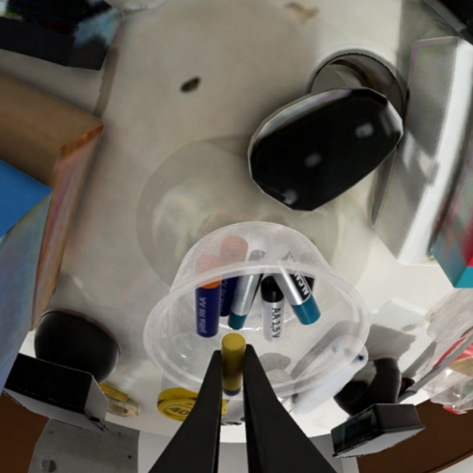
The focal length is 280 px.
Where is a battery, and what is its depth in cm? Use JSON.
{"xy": [211, 292], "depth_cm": 12.8}
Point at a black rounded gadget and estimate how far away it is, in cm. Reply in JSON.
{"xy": [316, 152], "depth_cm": 9.6}
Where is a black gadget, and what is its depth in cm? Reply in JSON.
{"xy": [75, 401], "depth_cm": 12.8}
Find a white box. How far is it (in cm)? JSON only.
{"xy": [438, 152], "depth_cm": 7.4}
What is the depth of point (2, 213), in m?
0.056
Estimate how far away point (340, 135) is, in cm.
9.1
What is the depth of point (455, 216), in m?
0.081
